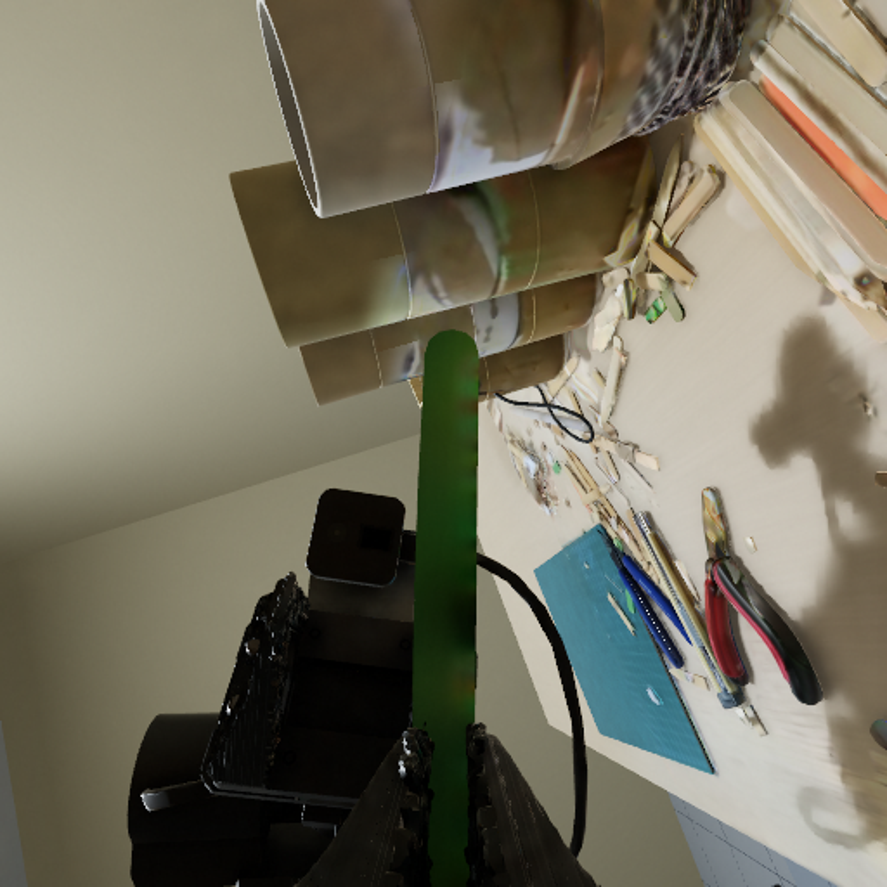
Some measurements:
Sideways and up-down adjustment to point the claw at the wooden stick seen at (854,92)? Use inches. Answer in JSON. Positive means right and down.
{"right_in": 5.5, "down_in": -5.5}
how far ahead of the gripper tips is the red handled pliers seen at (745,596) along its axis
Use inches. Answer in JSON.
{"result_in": 8.9}
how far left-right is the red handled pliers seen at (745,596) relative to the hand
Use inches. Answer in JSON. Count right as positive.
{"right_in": 6.8}
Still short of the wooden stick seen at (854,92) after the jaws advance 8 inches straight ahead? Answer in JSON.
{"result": false}
